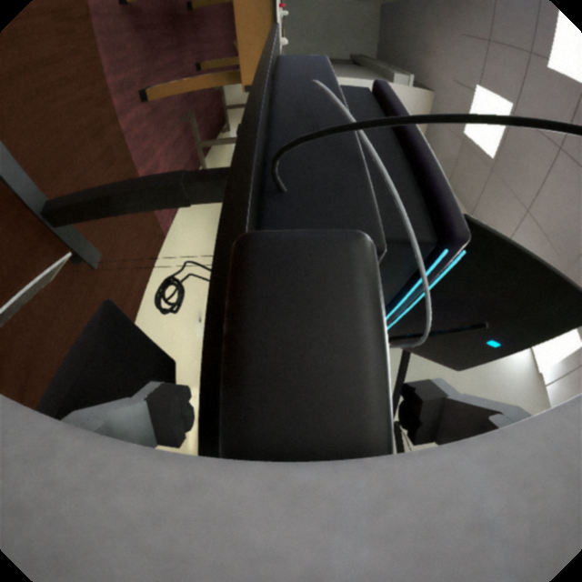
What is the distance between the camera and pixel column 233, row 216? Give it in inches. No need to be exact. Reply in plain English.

The distance from the camera to pixel column 233, row 216 is 5 inches.

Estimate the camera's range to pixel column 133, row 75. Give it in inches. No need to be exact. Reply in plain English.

The range from the camera to pixel column 133, row 75 is 36 inches.

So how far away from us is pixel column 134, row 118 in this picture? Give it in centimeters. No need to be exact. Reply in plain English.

From where the picture was taken, pixel column 134, row 118 is about 104 centimeters away.

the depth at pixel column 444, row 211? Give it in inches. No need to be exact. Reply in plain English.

The z-distance from the camera to pixel column 444, row 211 is 7 inches.

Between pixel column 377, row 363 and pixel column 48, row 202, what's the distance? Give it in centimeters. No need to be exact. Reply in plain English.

Measured point to point, pixel column 377, row 363 and pixel column 48, row 202 are 91 centimeters apart.

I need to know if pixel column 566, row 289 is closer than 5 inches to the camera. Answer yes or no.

no

